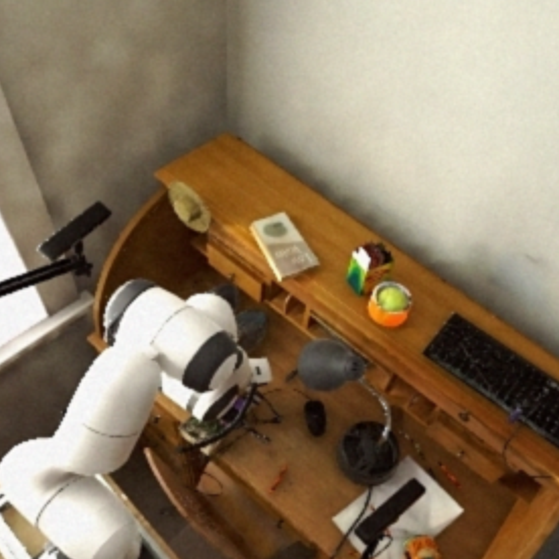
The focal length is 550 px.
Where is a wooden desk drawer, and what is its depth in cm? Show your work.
Location: (233, 268)
Edges: (206, 248), (265, 293)
Span in pixels = sqrt((265 - 206)^2 + (293 - 248)^2) = 74 px
Real span: about 21.4 cm
Distance = focal length * real span / span in pixels = 550 * 21.4 / 74 = 159.1 cm
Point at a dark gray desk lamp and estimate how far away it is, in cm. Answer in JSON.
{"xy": [331, 367], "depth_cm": 118.9}
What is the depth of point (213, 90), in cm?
151.3
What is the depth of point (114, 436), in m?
0.80
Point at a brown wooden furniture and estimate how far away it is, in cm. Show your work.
Location: (440, 424)
Edges: (432, 423), (500, 475)
Span in pixels = sqrt((500 - 432)^2 + (475 - 423)^2) = 86 px
Real span: about 20.1 cm
Distance = focal length * real span / span in pixels = 550 * 20.1 / 86 = 128.5 cm
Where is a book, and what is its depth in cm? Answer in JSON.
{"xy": [278, 229], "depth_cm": 130.6}
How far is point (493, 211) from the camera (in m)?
1.25
